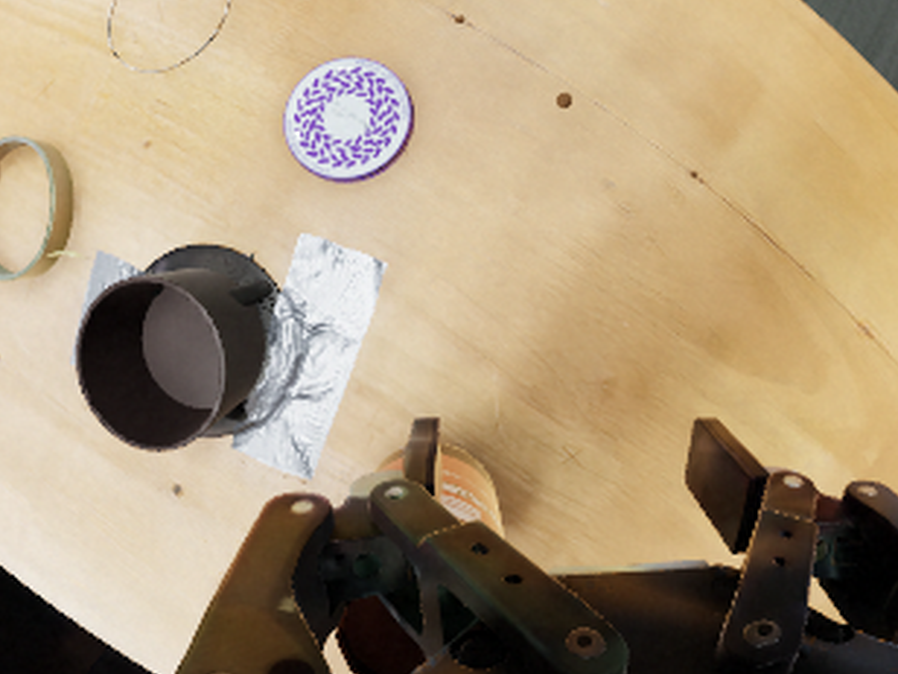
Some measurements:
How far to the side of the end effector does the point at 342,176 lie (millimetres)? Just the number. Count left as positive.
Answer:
86
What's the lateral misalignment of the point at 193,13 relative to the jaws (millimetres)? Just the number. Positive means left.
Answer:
175
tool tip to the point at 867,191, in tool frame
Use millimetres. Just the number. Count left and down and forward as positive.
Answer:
(-213, -83, 154)
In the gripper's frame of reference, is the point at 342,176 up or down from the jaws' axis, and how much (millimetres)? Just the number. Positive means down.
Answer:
-74
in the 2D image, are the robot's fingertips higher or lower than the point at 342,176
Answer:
lower
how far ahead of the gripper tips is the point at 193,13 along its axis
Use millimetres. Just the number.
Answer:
168
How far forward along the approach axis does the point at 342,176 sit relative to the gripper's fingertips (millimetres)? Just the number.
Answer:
143
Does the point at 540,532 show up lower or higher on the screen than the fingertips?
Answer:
lower
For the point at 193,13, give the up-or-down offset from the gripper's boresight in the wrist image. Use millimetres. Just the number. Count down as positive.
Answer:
-177
